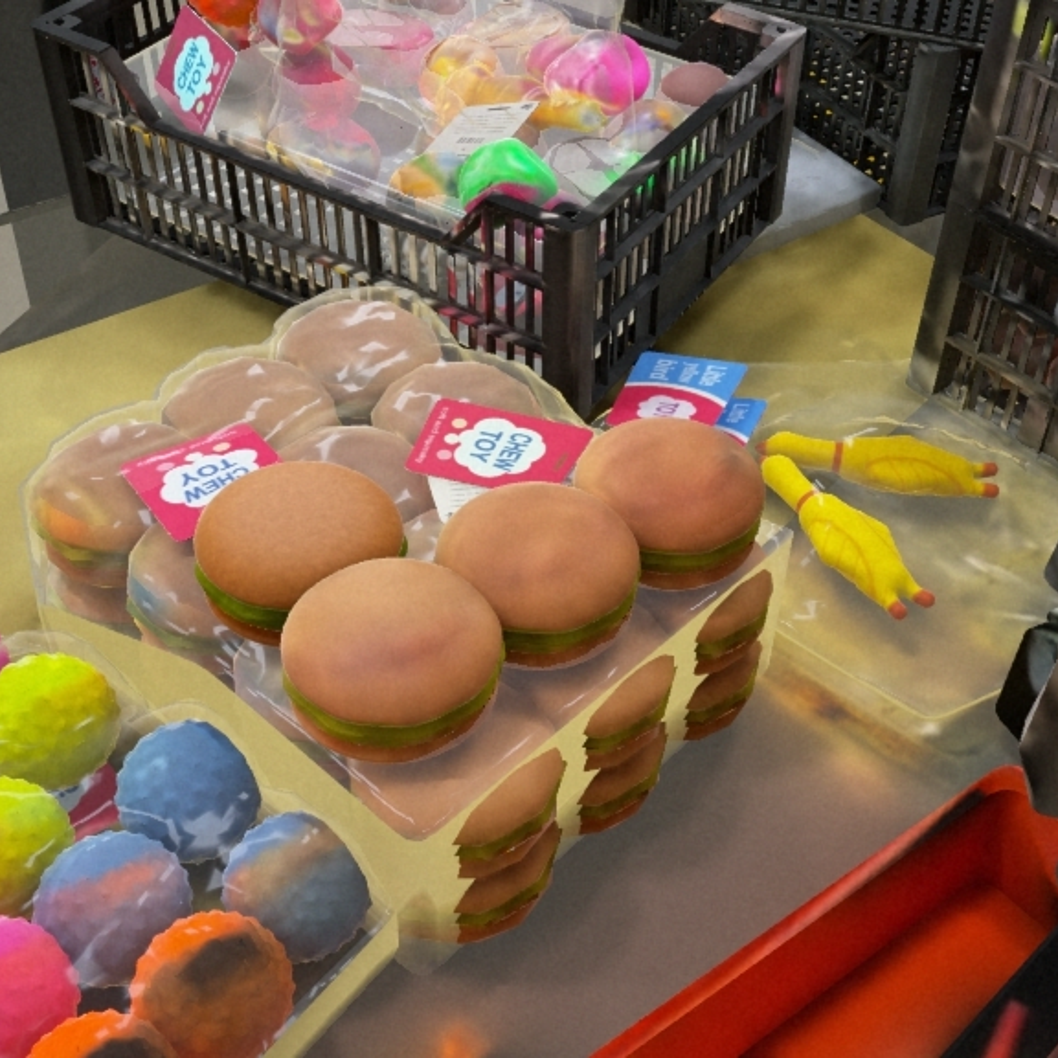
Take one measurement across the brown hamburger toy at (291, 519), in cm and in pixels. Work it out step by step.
True size ≈ 8.3 cm
Edges: (196, 579), (363, 475)
Apparent size = sqrt((363 - 196)^2 + (579 - 475)^2) = 197 px
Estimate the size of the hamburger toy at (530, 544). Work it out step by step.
True size ≈ 8.5 cm
Edges: (490, 488), (601, 642)
Apparent size = sqrt((601 - 490)^2 + (642 - 488)^2) = 190 px
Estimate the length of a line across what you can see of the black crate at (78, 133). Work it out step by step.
True size ≈ 46.5 cm
Edges: (73, 209), (782, 211)
Apparent size = sqrt((782 - 73)^2 + (211 - 209)^2) = 709 px
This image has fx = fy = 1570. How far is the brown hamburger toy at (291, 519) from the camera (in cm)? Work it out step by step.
Distance = focal length * true size / apparent size = 1570 * 8.3 / 197 = 66.1 cm
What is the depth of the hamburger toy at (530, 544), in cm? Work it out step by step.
Distance = focal length * true size / apparent size = 1570 * 8.5 / 190 = 70.2 cm
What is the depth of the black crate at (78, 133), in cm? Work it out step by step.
Distance = focal length * true size / apparent size = 1570 * 46.5 / 709 = 103.0 cm
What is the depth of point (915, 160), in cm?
111.1
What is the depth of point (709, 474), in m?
0.700
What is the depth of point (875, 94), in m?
1.134
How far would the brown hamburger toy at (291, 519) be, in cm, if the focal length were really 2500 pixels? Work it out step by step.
Distance = focal length * true size / apparent size = 2500 * 8.3 / 197 = 105.3 cm
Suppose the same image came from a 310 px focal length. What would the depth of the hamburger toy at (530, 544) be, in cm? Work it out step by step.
Distance = focal length * true size / apparent size = 310 * 8.5 / 190 = 13.9 cm
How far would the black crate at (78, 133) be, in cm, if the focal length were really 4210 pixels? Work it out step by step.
Distance = focal length * true size / apparent size = 4210 * 46.5 / 709 = 276.1 cm
